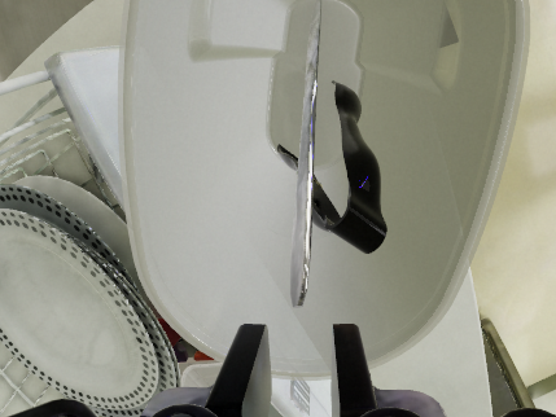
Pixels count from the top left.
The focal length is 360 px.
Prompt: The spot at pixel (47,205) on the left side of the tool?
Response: yep

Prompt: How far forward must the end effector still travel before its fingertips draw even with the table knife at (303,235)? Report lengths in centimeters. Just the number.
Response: 6.7

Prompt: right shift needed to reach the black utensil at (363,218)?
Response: yep

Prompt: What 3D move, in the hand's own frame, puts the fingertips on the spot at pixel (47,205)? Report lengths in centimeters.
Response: 23.7 to the left, 2.0 up and 17.1 forward

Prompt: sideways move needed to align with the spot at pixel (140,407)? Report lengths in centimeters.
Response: 19.8 to the left

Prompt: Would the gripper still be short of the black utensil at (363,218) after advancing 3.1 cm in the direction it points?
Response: yep

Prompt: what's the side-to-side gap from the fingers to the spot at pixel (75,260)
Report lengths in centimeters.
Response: 20.1 to the left

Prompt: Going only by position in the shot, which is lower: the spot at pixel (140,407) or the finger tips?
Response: the spot at pixel (140,407)

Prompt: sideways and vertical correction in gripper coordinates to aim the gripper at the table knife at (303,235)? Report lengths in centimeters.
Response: 0.2 to the left and 1.9 up

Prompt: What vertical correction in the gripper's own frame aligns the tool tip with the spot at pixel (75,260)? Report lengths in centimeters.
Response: 2.6 down

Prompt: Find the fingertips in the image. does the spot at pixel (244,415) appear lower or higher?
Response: lower

